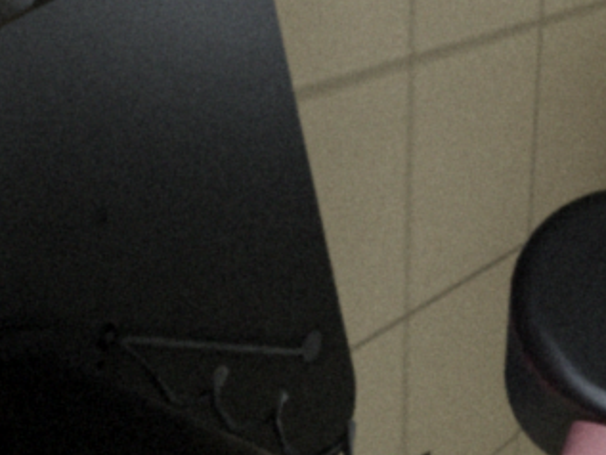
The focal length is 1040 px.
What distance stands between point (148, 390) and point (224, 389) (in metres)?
0.087

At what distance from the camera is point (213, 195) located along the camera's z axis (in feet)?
2.554

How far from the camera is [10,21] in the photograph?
0.606 m

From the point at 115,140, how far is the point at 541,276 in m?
0.641

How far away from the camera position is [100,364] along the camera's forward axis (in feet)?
2.340

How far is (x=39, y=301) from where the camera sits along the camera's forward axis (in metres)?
0.669

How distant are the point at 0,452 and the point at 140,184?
0.710 feet

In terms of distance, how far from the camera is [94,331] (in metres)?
0.714

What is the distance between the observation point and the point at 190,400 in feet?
2.364

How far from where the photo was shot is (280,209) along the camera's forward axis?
2.774 feet

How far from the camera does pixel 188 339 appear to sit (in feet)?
2.597

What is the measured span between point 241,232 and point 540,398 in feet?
2.445

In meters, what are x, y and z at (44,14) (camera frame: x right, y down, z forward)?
(-0.157, -0.130, 0.623)

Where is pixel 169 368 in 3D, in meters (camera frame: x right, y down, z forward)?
(-0.100, 0.105, 0.782)

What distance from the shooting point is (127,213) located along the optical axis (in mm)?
713

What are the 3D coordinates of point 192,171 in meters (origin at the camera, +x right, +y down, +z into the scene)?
(-0.081, -0.041, 0.755)

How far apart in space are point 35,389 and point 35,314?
7.1cm
